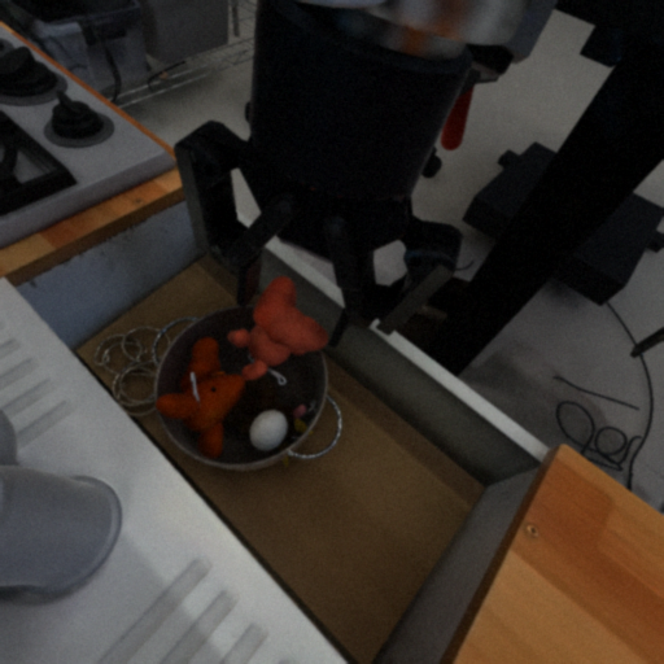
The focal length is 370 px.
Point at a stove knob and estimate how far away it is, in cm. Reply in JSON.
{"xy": [21, 81], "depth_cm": 30.5}
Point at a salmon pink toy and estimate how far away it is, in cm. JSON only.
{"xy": [265, 344], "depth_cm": 25.7}
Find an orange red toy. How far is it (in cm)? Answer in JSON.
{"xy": [200, 413], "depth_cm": 25.0}
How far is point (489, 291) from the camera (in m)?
0.525
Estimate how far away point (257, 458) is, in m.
0.285
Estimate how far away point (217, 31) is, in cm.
128.0
